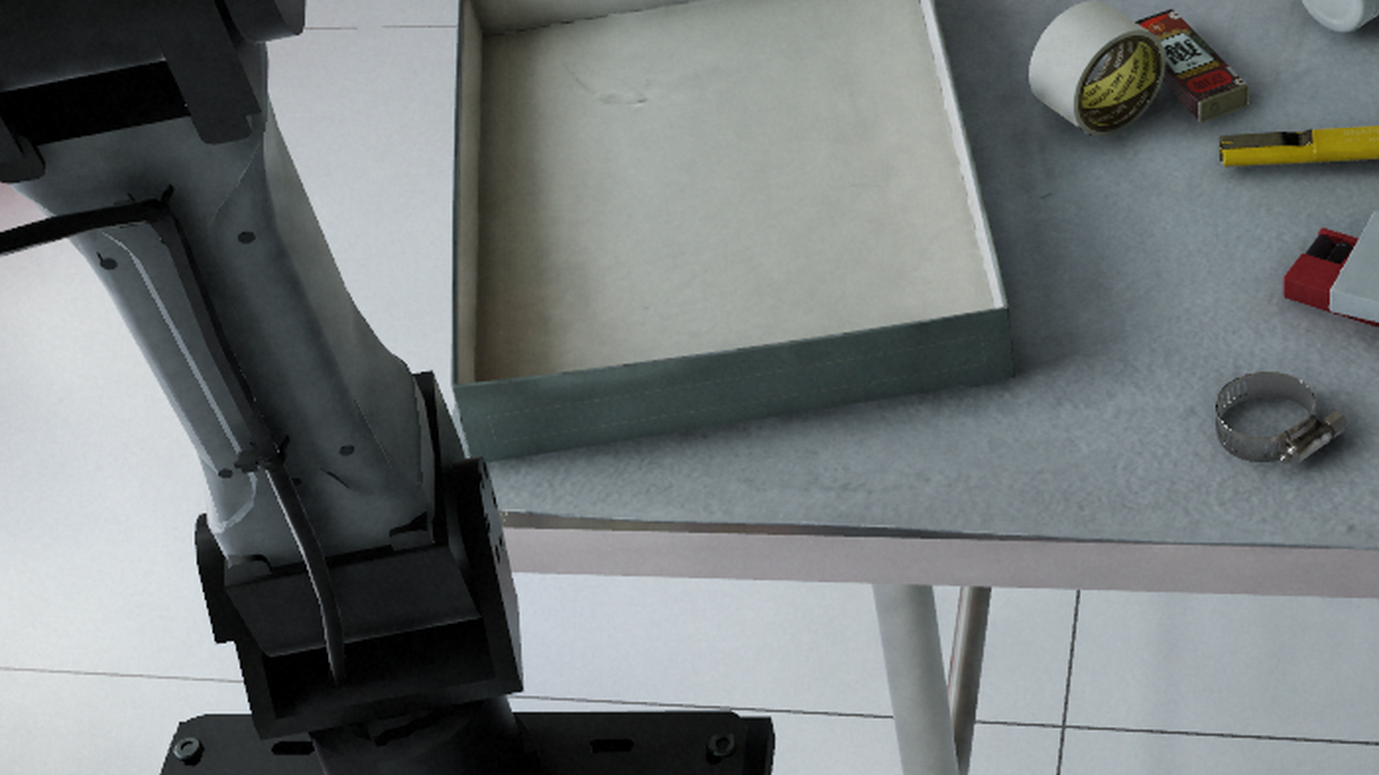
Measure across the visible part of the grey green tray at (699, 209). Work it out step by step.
True span ≈ 22.4 cm
Opposite edges: (452, 219), (967, 136)
Span in the image = sqrt((967 - 452)^2 + (219 - 136)^2) = 522 px
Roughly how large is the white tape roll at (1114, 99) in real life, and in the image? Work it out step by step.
True span ≈ 5.7 cm
Opposite edges: (1044, 33), (1150, 103)
Span in the image = sqrt((1150 - 1044)^2 + (103 - 33)^2) = 127 px
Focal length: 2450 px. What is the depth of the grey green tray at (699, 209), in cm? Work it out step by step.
Depth = focal length * true span / span in the image = 2450 * 22.4 / 522 = 105.1 cm
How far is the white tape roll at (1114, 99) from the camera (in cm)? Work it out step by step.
Depth = focal length * true span / span in the image = 2450 * 5.7 / 127 = 110.0 cm
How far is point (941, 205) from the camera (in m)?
1.019
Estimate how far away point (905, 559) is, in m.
0.901
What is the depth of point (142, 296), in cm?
59.6
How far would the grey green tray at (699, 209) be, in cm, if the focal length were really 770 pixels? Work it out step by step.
Depth = focal length * true span / span in the image = 770 * 22.4 / 522 = 33.0 cm
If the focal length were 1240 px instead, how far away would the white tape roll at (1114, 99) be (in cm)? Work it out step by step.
Depth = focal length * true span / span in the image = 1240 * 5.7 / 127 = 55.7 cm
